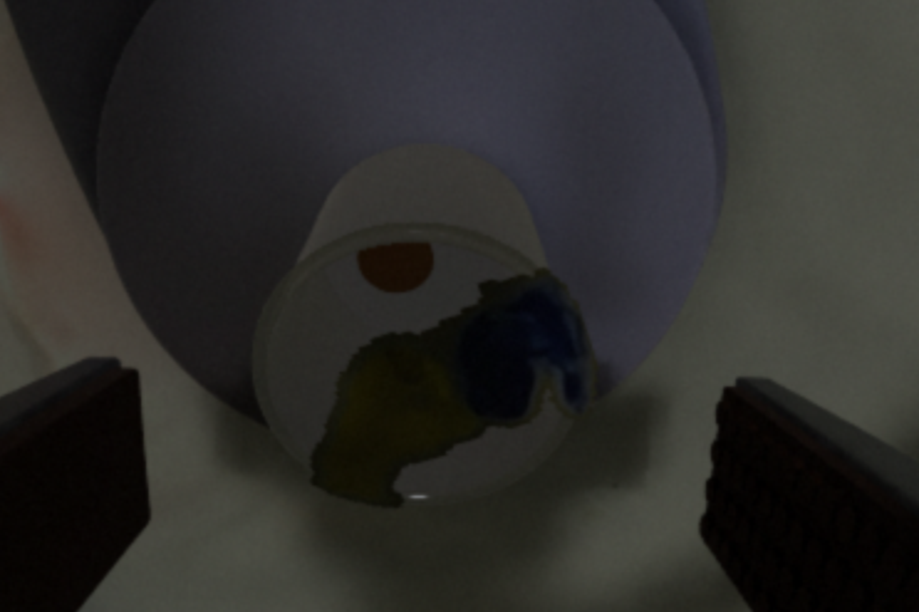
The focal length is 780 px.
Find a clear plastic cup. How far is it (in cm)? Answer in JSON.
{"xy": [429, 382], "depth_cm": 12.8}
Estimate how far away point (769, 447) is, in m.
0.073
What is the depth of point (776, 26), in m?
0.177
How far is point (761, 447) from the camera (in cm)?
7.5
